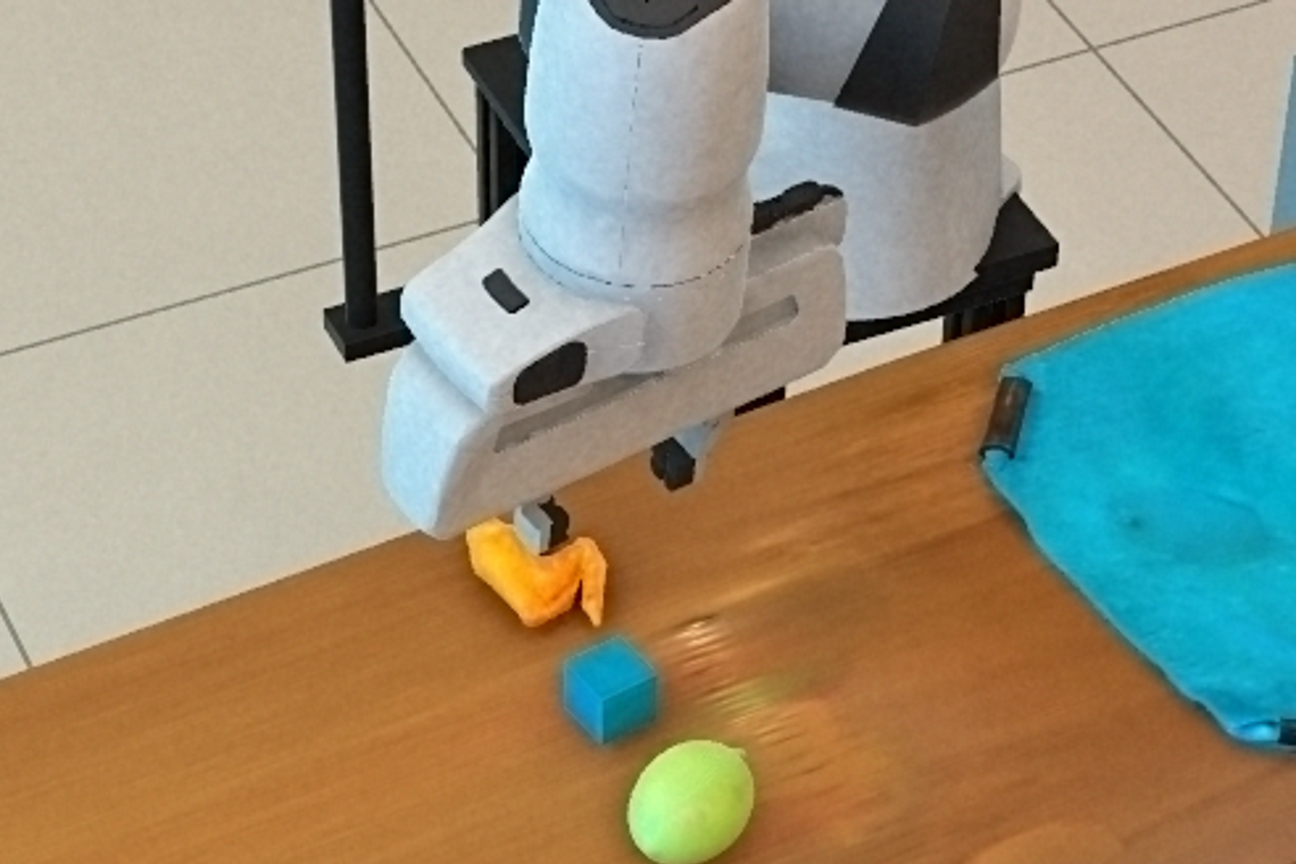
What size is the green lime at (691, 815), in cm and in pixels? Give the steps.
True size ≈ 5.0 cm
Edge pixels: (691, 740), (691, 863)
Size in pixels = 863 - 740 = 123 px
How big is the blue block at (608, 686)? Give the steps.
True size ≈ 3.8 cm
Edge pixels: (590, 649), (631, 731)
Size in pixels = √((631 - 590)² + (731 - 649)²) = 92 px
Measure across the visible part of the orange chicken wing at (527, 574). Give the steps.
True size ≈ 5.6 cm
Edge pixels: (474, 567), (602, 585)
Size in pixels = √((602 - 474)² + (585 - 567)²) = 129 px
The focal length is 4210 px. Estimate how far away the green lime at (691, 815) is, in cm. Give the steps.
Distance from the camera = focal length · true size / size in pixels = 4210 · 5.0 / 123 = 171.1 cm
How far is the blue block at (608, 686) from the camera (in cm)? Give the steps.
Distance from the camera = focal length · true size / size in pixels = 4210 · 3.8 / 92 = 173.9 cm
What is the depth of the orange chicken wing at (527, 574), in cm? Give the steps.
Distance from the camera = focal length · true size / size in pixels = 4210 · 5.6 / 129 = 182.8 cm
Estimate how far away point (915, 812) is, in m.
1.735
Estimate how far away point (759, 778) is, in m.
1.752
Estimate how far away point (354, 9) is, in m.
1.914
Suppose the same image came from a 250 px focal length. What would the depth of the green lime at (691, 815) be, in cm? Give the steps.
Distance from the camera = focal length · true size / size in pixels = 250 · 5.0 / 123 = 10.2 cm
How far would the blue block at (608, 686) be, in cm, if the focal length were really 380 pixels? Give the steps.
Distance from the camera = focal length · true size / size in pixels = 380 · 3.8 / 92 = 15.7 cm
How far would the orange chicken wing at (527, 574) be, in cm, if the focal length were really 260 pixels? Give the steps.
Distance from the camera = focal length · true size / size in pixels = 260 · 5.6 / 129 = 11.3 cm
